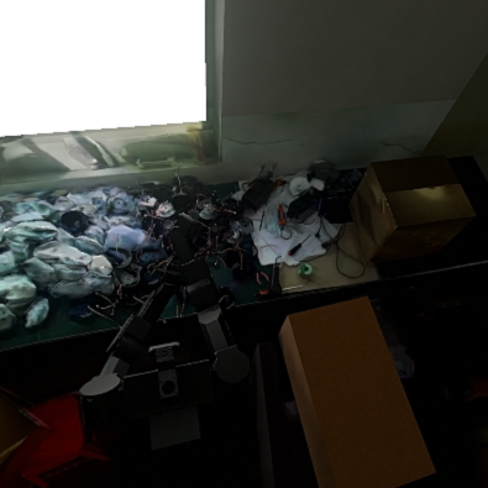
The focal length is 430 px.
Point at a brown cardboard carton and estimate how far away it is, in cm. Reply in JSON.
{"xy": [347, 455], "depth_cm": 128.1}
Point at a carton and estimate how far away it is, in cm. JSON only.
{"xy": [426, 193], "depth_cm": 199.2}
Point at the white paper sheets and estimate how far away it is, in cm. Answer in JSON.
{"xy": [300, 229], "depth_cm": 225.9}
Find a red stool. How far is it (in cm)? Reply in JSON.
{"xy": [56, 444], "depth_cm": 189.7}
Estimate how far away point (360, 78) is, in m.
1.895
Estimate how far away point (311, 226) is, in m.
2.276
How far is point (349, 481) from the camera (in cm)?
124.7
